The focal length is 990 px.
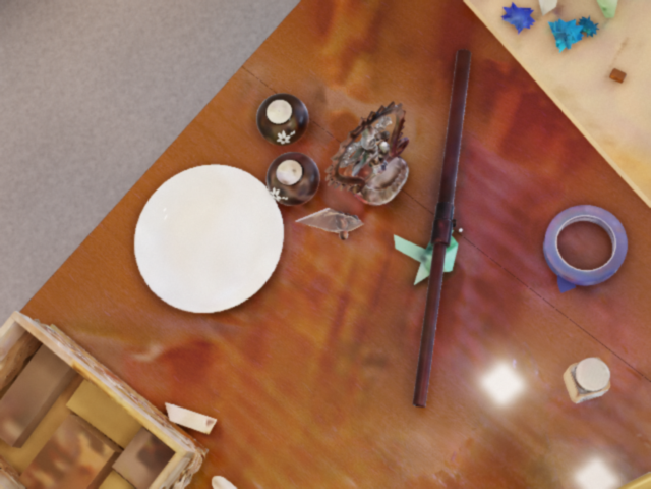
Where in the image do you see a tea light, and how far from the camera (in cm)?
(292, 176), 139.3 cm

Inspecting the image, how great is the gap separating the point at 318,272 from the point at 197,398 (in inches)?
9.69

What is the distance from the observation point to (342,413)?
1.354 m

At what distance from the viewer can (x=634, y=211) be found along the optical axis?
137.6 cm

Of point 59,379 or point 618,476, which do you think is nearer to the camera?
point 618,476

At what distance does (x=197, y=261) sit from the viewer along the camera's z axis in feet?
4.695

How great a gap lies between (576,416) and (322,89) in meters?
0.597

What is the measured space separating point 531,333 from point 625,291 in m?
0.140

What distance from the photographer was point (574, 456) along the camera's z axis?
130.1 cm

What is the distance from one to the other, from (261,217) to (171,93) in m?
1.030

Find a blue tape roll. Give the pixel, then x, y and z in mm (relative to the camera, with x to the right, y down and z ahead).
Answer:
[590,276], at (359, 43, 1336)

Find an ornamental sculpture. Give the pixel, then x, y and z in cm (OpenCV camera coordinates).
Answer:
(366, 182), at (5.8, -8.7, 139.1)

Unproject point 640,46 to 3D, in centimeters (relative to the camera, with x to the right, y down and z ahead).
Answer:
(45.8, -28.8, 143.7)

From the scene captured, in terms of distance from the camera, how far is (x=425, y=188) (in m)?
1.423

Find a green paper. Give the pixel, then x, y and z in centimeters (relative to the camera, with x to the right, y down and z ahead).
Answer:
(405, 248), at (11.3, 0.5, 140.1)

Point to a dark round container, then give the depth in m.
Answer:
(285, 195), 1.396 m

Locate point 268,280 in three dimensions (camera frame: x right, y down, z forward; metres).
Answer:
(-0.083, 0.052, 1.417)

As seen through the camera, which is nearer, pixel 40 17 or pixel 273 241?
pixel 273 241

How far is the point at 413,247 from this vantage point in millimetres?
1398

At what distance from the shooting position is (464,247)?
4.572 feet

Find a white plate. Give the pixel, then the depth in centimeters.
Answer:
(197, 219), 144.8 centimeters

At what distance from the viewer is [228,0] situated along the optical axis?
2415 mm

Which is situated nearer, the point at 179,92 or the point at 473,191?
the point at 473,191
